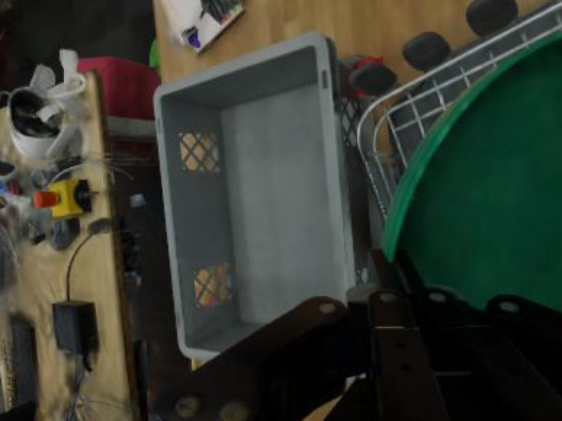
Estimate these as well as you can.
Estimate how far from the lens pixel x=388, y=280 is.
about 137 mm
depth of pixel x=437, y=340
about 108 mm
Distance of pixel x=433, y=160 from the lens?
about 168 mm
Need depth of pixel x=249, y=389 from the camera.
about 87 mm
For the log: distance between pixel x=388, y=280 and pixel x=433, y=160?
about 59 mm
Could you estimate how far pixel x=427, y=385 is from the camera?
about 80 mm
Tell me the distance from the viewpoint to pixel x=418, y=344.
about 93 mm
